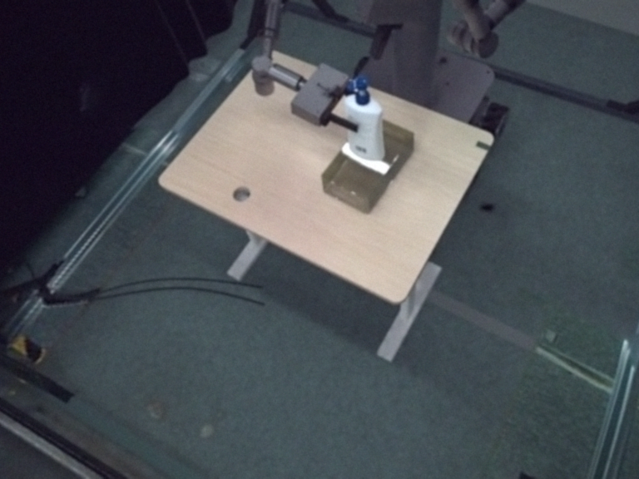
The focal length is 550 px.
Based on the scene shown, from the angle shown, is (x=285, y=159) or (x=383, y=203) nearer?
(x=383, y=203)

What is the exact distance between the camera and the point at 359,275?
55.05 inches

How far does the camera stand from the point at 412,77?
191.2cm

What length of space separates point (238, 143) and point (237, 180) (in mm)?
136

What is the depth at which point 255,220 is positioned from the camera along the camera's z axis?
4.966 ft

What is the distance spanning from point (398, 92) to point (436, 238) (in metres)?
0.804

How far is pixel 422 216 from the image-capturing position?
1.458m

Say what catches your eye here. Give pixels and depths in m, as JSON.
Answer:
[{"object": "translucent storage bin", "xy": [362, 182], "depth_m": 1.441}, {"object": "white pump bottle", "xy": [363, 145], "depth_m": 1.409}]

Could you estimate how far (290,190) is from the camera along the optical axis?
154.9 centimetres

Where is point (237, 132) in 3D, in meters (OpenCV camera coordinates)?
(-0.247, -0.323, 1.670)

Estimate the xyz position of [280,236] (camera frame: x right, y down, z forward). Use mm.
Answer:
(-104, -8, 1481)

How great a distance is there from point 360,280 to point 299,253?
181 mm

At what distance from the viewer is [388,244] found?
143.0 centimetres

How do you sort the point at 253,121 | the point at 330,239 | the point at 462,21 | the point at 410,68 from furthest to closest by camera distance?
the point at 410,68, the point at 253,121, the point at 330,239, the point at 462,21

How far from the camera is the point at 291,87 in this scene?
138.8 centimetres

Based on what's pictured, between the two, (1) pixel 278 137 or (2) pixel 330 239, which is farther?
(1) pixel 278 137

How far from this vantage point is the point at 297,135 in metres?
1.640

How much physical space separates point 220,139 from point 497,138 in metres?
1.170
